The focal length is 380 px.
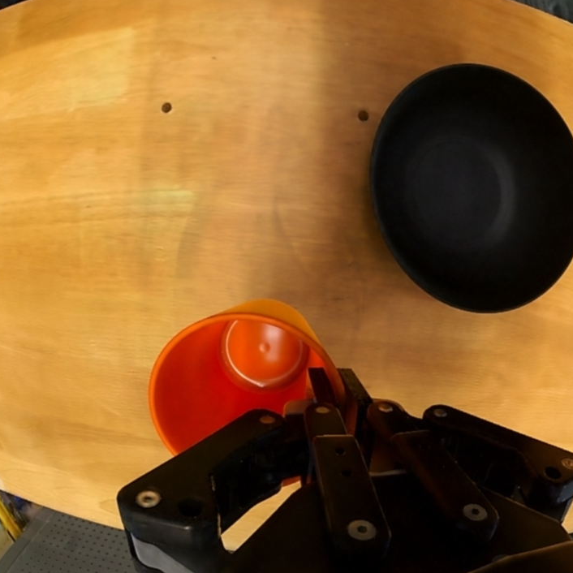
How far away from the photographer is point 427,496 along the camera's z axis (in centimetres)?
7.5

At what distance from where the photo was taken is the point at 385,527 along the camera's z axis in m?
0.06

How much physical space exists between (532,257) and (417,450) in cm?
24.4

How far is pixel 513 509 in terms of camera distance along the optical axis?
7.0 centimetres

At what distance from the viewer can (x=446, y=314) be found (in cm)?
30.5

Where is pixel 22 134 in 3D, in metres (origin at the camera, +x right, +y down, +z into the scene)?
(-0.254, -0.151, 0.291)

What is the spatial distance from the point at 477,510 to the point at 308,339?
0.267ft

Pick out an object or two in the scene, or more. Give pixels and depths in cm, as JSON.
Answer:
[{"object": "black bowl", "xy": [509, 231], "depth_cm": 28.0}]

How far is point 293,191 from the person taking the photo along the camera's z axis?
11.56 inches

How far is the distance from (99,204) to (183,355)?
8.16 inches

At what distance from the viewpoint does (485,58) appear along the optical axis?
26.5 centimetres

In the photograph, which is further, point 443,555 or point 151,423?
point 151,423

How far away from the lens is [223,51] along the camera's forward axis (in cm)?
27.5

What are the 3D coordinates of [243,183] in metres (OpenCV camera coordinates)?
(-0.034, -0.082, 0.294)

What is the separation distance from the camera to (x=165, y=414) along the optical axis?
14.9 cm

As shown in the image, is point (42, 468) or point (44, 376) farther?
point (42, 468)

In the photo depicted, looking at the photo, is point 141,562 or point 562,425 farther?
point 562,425

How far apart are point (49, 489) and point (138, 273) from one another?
1.014ft
